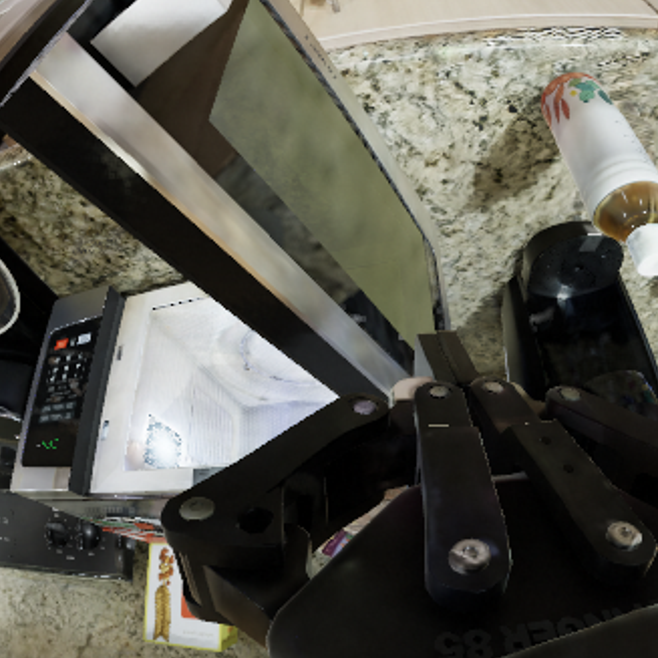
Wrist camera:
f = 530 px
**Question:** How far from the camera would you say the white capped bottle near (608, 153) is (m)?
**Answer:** 0.338

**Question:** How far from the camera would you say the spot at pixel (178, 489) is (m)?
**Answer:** 0.471

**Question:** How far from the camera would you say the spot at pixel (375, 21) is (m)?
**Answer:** 0.502

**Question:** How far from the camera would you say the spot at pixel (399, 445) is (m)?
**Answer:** 0.115

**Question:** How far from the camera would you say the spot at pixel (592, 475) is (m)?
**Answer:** 0.083

